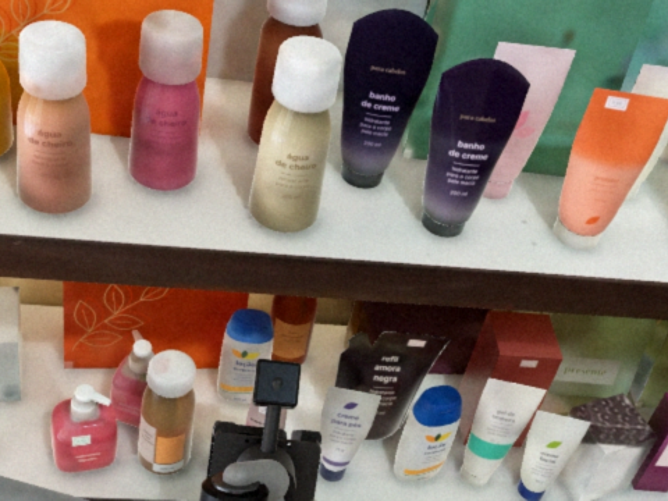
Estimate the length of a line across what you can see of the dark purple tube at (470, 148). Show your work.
Physical span: about 6.8 cm
Edges: (430, 134), (499, 158)
Span in pixels = sqrt((499 - 430)^2 + (158 - 134)^2) = 73 px
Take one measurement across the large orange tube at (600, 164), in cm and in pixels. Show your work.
Physical span: about 6.9 cm
Edges: (570, 151), (635, 180)
Span in pixels = sqrt((635 - 570)^2 + (180 - 151)^2) = 71 px
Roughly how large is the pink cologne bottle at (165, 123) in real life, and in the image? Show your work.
Physical span: about 16.6 cm
Edges: (161, 190), (173, 9)
Span in pixels = sqrt((173 - 161)^2 + (190 - 9)^2) = 181 px
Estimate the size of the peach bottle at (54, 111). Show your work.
Physical span: about 16.9 cm
Edges: (54, 21), (54, 213)
Span in pixels = 213 - 21 = 192 px
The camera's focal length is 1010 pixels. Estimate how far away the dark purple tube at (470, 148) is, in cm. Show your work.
Distance from the camera = focal length * physical span / span in pixels = 1010 * 6.8 / 73 = 94.1 cm
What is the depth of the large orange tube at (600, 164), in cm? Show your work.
Distance from the camera = focal length * physical span / span in pixels = 1010 * 6.9 / 71 = 98.2 cm
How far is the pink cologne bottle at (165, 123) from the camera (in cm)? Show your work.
Distance from the camera = focal length * physical span / span in pixels = 1010 * 16.6 / 181 = 92.6 cm
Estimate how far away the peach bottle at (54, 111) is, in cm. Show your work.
Distance from the camera = focal length * physical span / span in pixels = 1010 * 16.9 / 192 = 88.9 cm
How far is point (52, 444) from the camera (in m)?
1.125
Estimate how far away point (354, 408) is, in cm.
111.1
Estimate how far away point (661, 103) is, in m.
0.894
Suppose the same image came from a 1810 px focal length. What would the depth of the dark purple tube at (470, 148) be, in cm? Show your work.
Distance from the camera = focal length * physical span / span in pixels = 1810 * 6.8 / 73 = 168.6 cm
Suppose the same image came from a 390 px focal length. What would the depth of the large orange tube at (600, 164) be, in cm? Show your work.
Distance from the camera = focal length * physical span / span in pixels = 390 * 6.9 / 71 = 37.9 cm
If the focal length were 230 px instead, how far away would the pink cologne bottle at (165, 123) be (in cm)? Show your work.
Distance from the camera = focal length * physical span / span in pixels = 230 * 16.6 / 181 = 21.1 cm
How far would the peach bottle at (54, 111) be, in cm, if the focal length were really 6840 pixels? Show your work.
Distance from the camera = focal length * physical span / span in pixels = 6840 * 16.9 / 192 = 602.1 cm
